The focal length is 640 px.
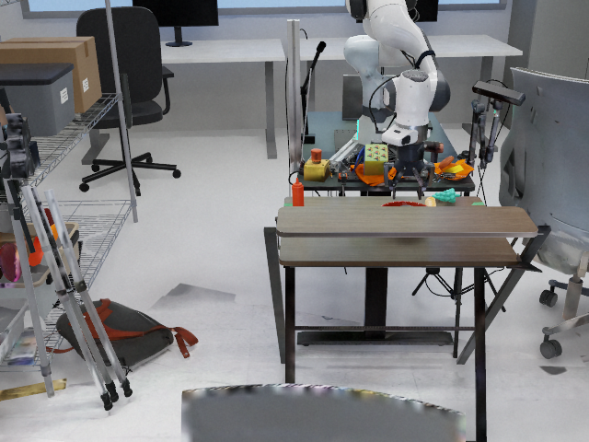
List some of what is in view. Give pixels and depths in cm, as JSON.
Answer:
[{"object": "colourful cloth cube", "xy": [375, 157], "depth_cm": 213.5}, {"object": "red squeeze bottle", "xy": [296, 200], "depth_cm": 193.7}, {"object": "orange cloth", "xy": [467, 169], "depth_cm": 219.4}, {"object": "yellow emergency stop box", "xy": [320, 167], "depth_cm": 217.8}]

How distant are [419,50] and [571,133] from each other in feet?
2.05

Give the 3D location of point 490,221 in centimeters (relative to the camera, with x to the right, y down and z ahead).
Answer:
(48.4, 0.1, 158.5)

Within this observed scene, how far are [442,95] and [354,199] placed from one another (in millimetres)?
465

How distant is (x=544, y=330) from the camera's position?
2424 mm

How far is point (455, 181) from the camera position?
218.3cm

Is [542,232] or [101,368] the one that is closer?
[542,232]

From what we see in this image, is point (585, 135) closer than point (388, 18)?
No

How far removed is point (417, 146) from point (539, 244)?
15.72 inches

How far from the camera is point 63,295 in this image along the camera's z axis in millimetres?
2051

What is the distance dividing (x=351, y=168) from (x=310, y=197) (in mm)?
242

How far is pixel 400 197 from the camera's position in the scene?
6.807 ft

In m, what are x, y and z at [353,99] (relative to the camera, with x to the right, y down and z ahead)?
(0.263, -0.536, 2.850)

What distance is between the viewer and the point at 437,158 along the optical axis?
233.1 centimetres

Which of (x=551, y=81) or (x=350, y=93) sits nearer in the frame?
(x=551, y=81)

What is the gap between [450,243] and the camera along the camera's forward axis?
1.77 m

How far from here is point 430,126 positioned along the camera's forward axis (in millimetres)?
2748

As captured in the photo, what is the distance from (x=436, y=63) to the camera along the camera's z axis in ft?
5.89
